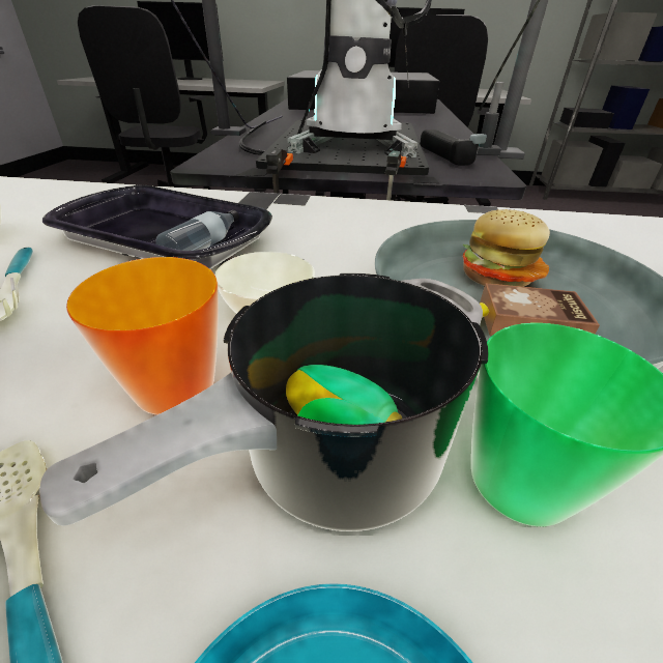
depth of the pot seen at (275, 340)
Estimated at 22.4 centimetres.
I need the depth offset of the toy burger seen at (503, 262) relative to the green cup seen at (546, 377), please.
Something like 14.6 centimetres.
Compare the depth of the pasta server seen at (25, 253) and the orange cup seen at (166, 327). Which is farther?
My answer is the pasta server.
In terms of depth, which comes first from the camera: pixel (371, 126) or pixel (233, 217)?
It looks like pixel (233, 217) is nearer.
Report the depth value at pixel (425, 231).
It's 41.9 centimetres away.
How far is pixel (193, 606) from me, looking through this camera?
Roughly 16.2 centimetres.
